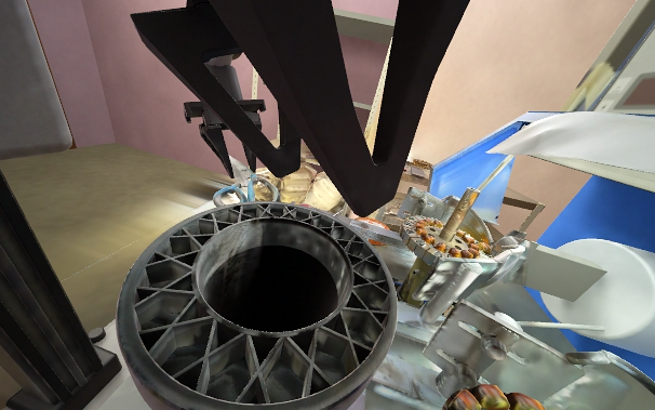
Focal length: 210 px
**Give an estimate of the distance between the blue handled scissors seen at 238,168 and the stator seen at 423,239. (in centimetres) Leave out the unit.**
30.9

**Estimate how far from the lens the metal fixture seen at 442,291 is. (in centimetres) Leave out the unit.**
23.9

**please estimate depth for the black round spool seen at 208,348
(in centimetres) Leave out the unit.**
8.6

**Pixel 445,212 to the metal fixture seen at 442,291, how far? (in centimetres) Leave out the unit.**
19.7

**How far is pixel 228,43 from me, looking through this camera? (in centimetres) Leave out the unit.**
8.4

